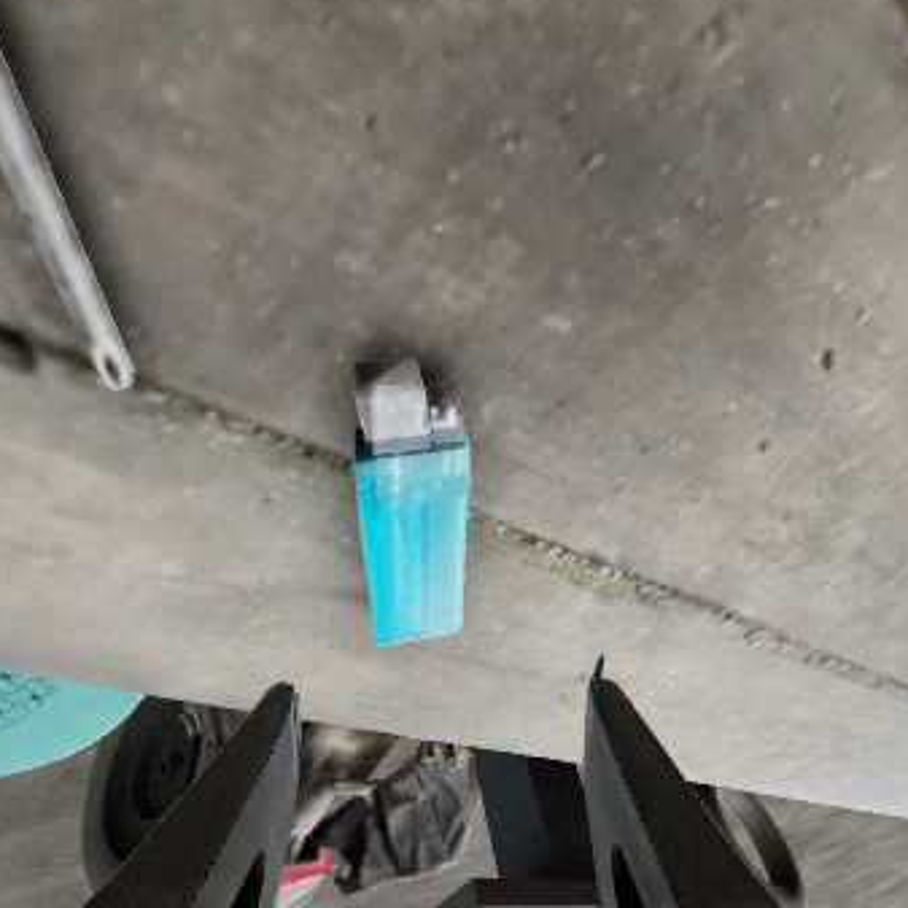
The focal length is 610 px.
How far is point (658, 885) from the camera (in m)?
0.061
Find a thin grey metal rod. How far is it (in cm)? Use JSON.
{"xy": [6, 138], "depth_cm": 8.6}
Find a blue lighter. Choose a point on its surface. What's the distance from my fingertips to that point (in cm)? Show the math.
Where the fingertips would meet: pixel (443, 708), depth ~ 9.5 cm
Blue lighter: pixel (413, 462), depth ~ 12.3 cm
Ahead = object depth - fingertip depth = 12.3 - 9.5 = 2.8 cm
Right of the fingertips ~ -0.7 cm
Down from the fingertips ~ -3.4 cm
Total distance = sqrt(ahead**2 + right**2 + down**2) = sqrt(2.8**2 + (-0.7)**2 + (-3.4)**2) = 4.5 cm
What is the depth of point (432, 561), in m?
0.141
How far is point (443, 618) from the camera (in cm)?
15.5
